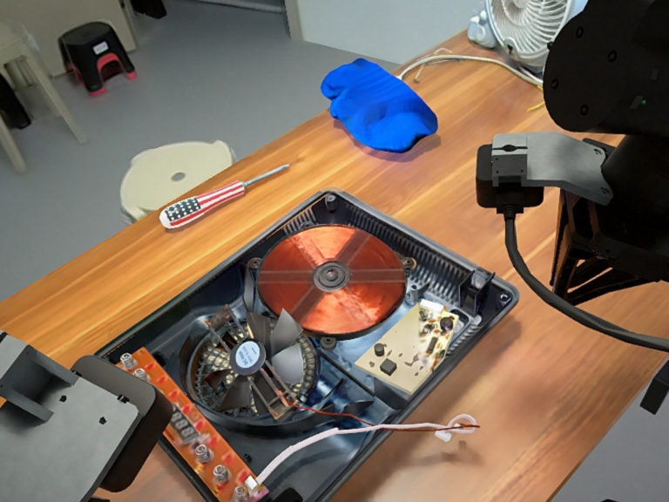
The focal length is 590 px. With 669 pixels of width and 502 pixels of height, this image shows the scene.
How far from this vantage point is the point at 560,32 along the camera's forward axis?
29.2 centimetres

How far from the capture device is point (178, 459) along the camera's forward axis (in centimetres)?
49.3

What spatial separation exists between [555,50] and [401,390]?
0.352 m

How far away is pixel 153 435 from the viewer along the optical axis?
0.242 metres

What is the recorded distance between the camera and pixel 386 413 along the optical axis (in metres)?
0.545

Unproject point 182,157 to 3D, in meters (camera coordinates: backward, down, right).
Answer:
(-1.405, -0.223, -0.362)

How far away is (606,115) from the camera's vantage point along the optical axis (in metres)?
0.266

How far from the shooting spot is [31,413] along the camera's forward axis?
222 mm

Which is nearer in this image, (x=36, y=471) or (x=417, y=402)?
(x=36, y=471)

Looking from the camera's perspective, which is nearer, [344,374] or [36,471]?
[36,471]

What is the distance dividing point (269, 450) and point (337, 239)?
0.789ft

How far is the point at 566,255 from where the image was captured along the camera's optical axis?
14.93 inches

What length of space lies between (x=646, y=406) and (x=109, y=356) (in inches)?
46.16

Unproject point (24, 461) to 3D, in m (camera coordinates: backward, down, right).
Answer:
(-0.219, 0.078, -0.115)

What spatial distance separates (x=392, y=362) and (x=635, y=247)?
279 millimetres

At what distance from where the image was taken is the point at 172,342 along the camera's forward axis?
24.24 inches

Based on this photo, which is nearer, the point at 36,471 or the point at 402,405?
the point at 36,471
